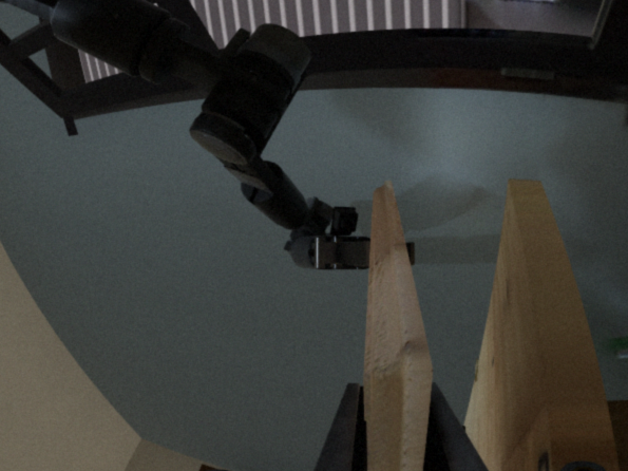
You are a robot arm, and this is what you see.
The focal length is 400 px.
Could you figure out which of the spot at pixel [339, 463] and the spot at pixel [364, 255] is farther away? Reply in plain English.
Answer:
I think the spot at pixel [364, 255].
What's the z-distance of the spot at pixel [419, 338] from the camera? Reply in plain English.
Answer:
Somewhere near 0.104 m.
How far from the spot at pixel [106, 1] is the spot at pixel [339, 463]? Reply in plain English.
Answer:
Just about 0.454 m.
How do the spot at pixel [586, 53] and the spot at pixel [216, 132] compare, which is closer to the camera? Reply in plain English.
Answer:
It looks like the spot at pixel [216, 132] is nearer.
